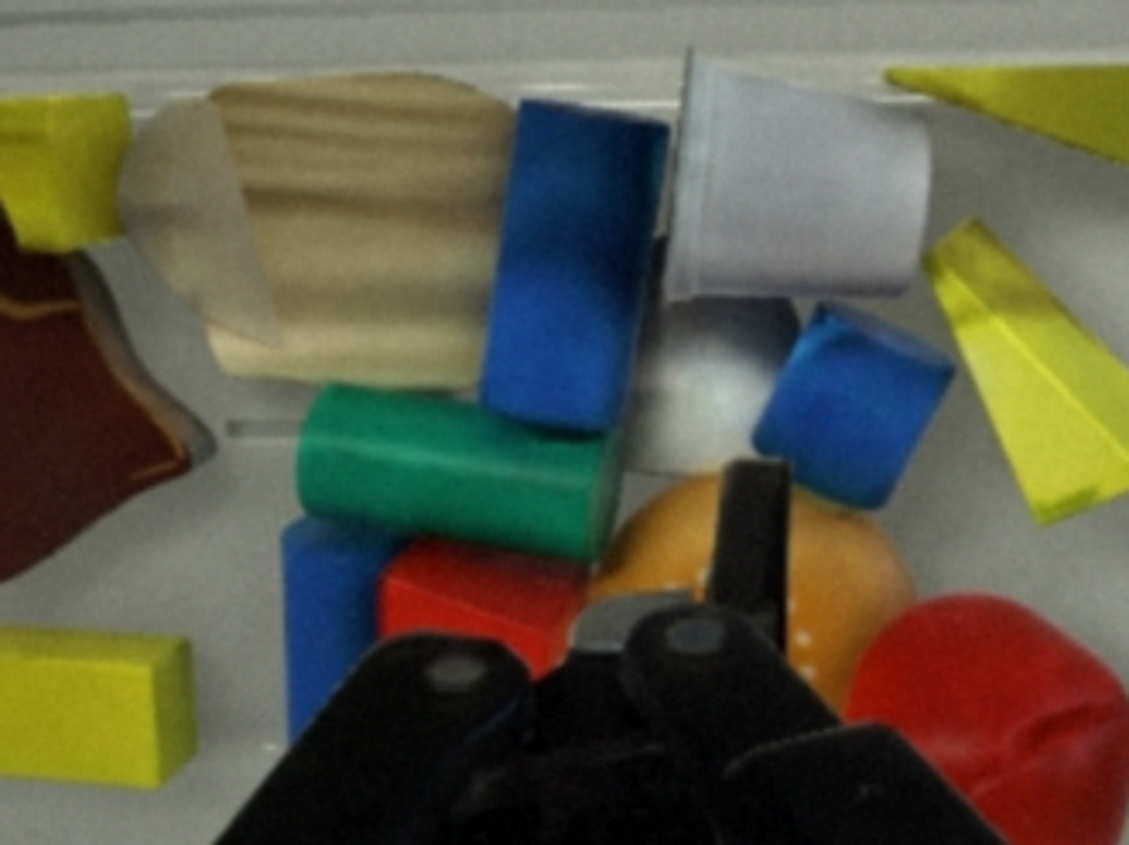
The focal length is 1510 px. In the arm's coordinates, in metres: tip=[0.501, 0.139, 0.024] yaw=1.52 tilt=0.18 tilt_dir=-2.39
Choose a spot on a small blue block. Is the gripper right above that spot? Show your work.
Small blue block: pixel (857, 408)
Going straight down, the gripper lands at: (993, 336)
Gap right in the image ~ -0.025 m
Gap up in the image ~ -0.015 m
Image right, in the arm's axes = (cos(yaw), sin(yaw)) = (cos(1.52), sin(1.52)) = (0.051, 0.999)
Image up, in the arm's axes = (-sin(yaw), cos(yaw)) = (-0.999, 0.051)
Move = gap right * image right + gap up * image up = -0.025 * (0.051, 0.999) + (-0.015) * (-0.999, 0.051) = (0.014, -0.026) m
Goal = tip + move = (0.501, 0.139) + (0.014, -0.026) = (0.515, 0.113) m
Distance to move = sqrt(0.014**2 + (-0.026)**2) = 0.030 m
Lined up (within 0.02 m)? 0.030 >= 0.02, so no
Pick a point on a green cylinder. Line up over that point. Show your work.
Green cylinder: pixel (559, 511)
Going straight down, the gripper lands at: (993, 336)
Gap right in the image ~ -0.081 m
Gap up in the image ~ -0.037 m
Image right, in the arm's axes = (cos(yaw), sin(yaw)) = (cos(1.52), sin(1.52)) = (0.051, 0.999)
Image up, in the arm's axes = (-sin(yaw), cos(yaw)) = (-0.999, 0.051)
Move = gap right * image right + gap up * image up = -0.081 * (0.051, 0.999) + (-0.037) * (-0.999, 0.051) = (0.033, -0.083) m
Goal = tip + move = (0.501, 0.139) + (0.033, -0.083) = (0.534, 0.056) m
Distance to move = sqrt(0.033**2 + (-0.083)**2) = 0.089 m
Lined up before the move (within 0.02 m)? 0.089 >= 0.02, so no
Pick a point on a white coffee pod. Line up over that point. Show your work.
White coffee pod: pixel (850, 230)
Going straight down, the gripper lands at: (993, 336)
Gap right in the image ~ -0.027 m
Gap up in the image ~ 0.020 m
Image right, in the arm's axes = (cos(yaw), sin(yaw)) = (cos(1.52), sin(1.52)) = (0.051, 0.999)
Image up, in the arm's axes = (-sin(yaw), cos(yaw)) = (-0.999, 0.051)
Move = gap right * image right + gap up * image up = -0.027 * (0.051, 0.999) + 0.020 * (-0.999, 0.051) = (-0.021, -0.026) m
Goal = tip + move = (0.501, 0.139) + (-0.021, -0.026) = (0.480, 0.113) m
Distance to move = sqrt((-0.021)**2 + (-0.026)**2) = 0.033 m
Lined up before the move (within 0.02 m)? 0.033 >= 0.02, so no
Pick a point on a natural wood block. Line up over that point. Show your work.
Natural wood block: pixel (347, 172)
Going straight down, the gripper lands at: (993, 336)
Gap right in the image ~ -0.128 m
Gap up in the image ~ 0.026 m
Image right, in the arm's axes = (cos(yaw), sin(yaw)) = (cos(1.52), sin(1.52)) = (0.051, 0.999)
Image up, in the arm's axes = (-sin(yaw), cos(yaw)) = (-0.999, 0.051)
Move = gap right * image right + gap up * image up = -0.128 * (0.051, 0.999) + 0.026 * (-0.999, 0.051) = (-0.033, -0.127) m
Goal = tip + move = (0.501, 0.139) + (-0.033, -0.127) = (0.468, 0.012) m
Distance to move = sqrt((-0.033)**2 + (-0.127)**2) = 0.131 m
Lined up before the move (within 0.02 m)? 0.131 >= 0.02, so no
